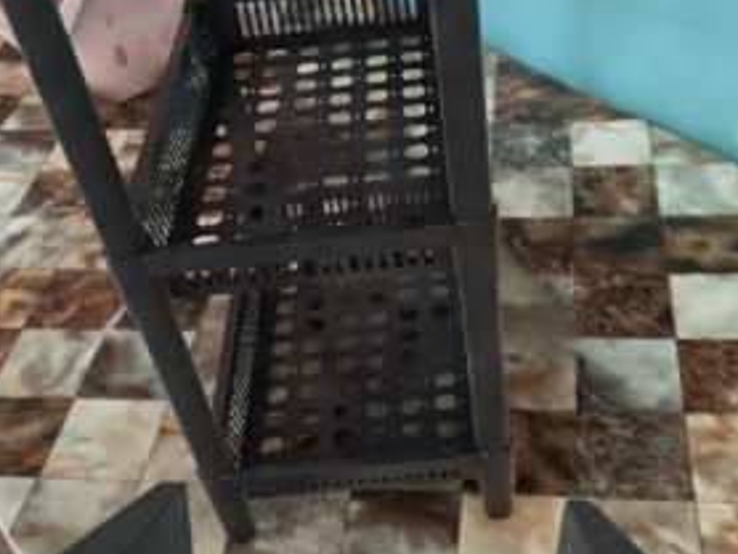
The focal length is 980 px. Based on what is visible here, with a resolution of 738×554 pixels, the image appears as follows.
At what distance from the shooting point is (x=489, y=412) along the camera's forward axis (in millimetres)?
482

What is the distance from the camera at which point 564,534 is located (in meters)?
0.107

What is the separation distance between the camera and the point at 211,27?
61.0 centimetres

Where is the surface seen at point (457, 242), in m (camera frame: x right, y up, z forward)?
(0.038, 0.014, 0.411)

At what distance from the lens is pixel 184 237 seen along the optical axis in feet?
1.581

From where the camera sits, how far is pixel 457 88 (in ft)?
1.192

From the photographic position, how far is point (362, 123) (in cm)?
53.7

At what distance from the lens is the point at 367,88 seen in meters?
0.564

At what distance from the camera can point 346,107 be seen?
0.552 metres

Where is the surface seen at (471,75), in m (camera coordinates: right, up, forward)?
(0.038, 0.074, 0.360)

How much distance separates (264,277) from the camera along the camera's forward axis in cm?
45.1
